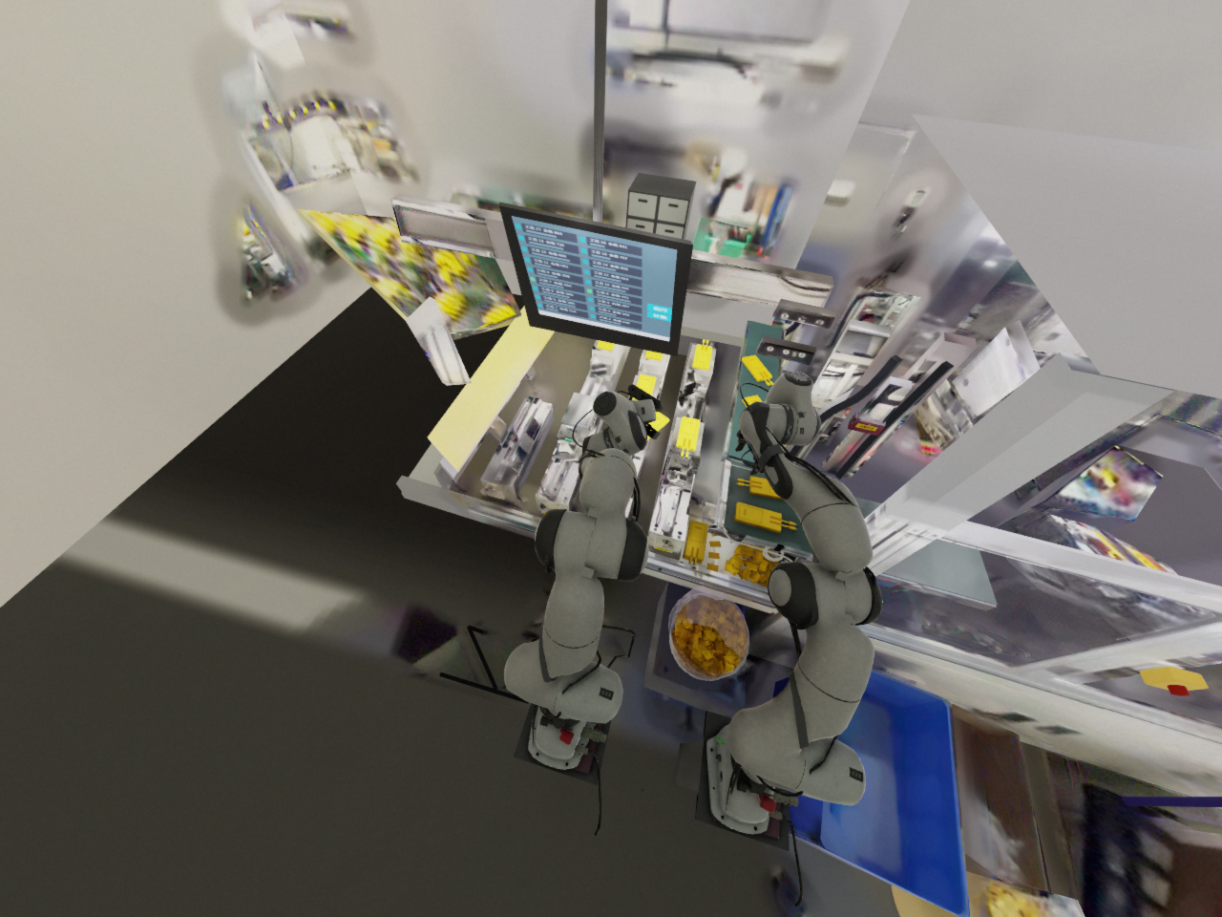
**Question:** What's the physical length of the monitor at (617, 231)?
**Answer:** 2.0 feet.

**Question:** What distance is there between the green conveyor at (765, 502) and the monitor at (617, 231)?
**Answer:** 3.2 feet.

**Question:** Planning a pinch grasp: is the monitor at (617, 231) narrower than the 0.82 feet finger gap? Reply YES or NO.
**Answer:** NO.

